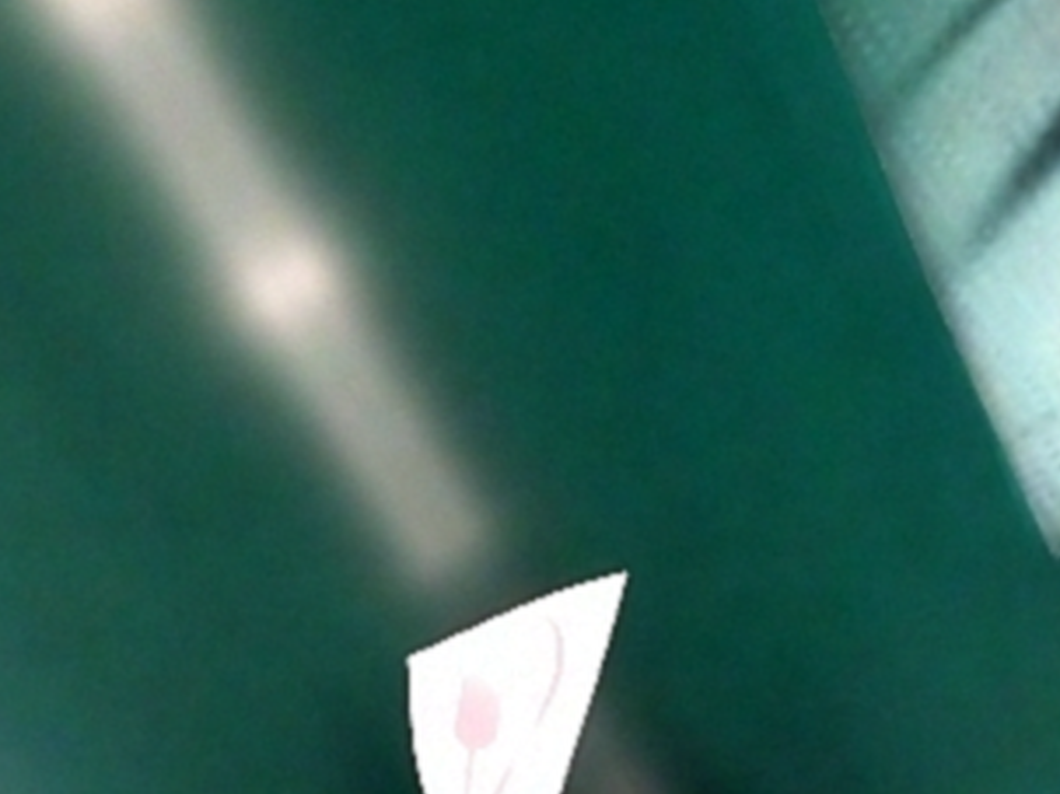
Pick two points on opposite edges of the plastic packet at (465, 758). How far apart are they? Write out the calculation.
True size ≈ 3.5 cm
Opposite edges: (413, 745), (562, 784)
Size in pixels = √((562 - 413)² + (784 - 745)²) = 154 px
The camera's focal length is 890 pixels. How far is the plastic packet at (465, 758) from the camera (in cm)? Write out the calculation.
Distance = focal length · true size / size in pixels = 890 · 3.5 / 154 = 20.2 cm
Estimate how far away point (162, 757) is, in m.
0.202
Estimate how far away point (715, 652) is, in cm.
20.7
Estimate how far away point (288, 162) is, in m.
0.170
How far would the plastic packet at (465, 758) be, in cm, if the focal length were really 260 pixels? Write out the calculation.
Distance = focal length · true size / size in pixels = 260 · 3.5 / 154 = 5.9 cm
